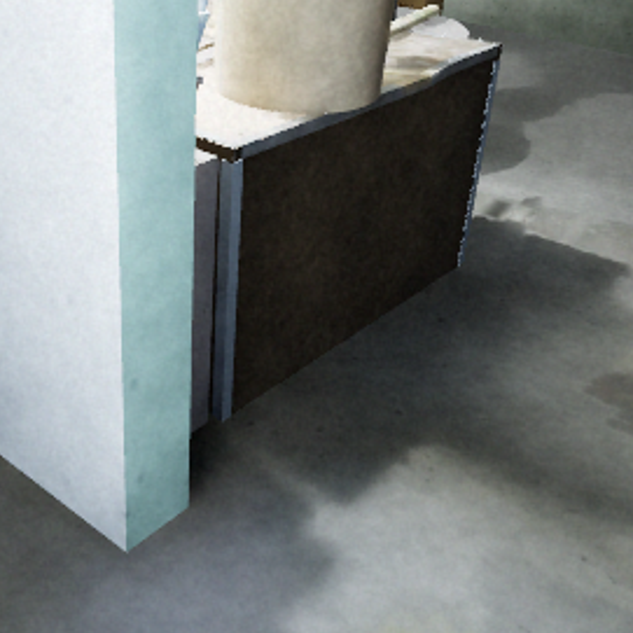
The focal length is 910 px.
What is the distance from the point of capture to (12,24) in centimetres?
94.3

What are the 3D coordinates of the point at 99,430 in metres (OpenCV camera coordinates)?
(-0.280, 0.145, 1.144)

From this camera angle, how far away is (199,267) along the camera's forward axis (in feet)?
4.249

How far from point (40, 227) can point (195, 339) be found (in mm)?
362

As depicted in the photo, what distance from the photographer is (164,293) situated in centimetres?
107.2

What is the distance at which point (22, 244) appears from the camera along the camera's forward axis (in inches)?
43.06

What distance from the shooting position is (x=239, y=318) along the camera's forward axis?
4.606ft

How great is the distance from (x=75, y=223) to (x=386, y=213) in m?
0.768

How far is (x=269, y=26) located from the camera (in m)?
1.308

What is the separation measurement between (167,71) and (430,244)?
3.305 ft

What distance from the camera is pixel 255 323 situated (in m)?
1.447

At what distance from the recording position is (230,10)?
132.9 cm

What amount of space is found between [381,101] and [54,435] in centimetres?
74.8

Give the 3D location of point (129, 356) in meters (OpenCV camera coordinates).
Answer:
(-0.224, 0.046, 1.063)

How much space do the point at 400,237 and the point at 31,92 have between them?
0.910m

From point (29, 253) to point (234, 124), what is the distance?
38.4cm

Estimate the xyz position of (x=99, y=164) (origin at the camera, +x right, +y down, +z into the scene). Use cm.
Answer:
(-23.3, -16.4, 94.2)

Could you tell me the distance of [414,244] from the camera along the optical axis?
1.799 m
